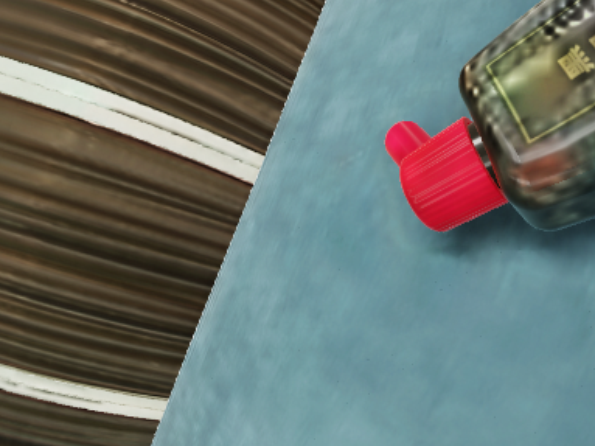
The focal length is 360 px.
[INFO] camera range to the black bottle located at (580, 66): 0.058m
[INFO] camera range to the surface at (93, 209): 0.495m
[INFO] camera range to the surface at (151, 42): 0.494m
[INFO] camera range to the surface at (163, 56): 0.511m
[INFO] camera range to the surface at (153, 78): 0.510m
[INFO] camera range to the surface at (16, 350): 0.455m
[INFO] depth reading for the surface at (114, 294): 0.537m
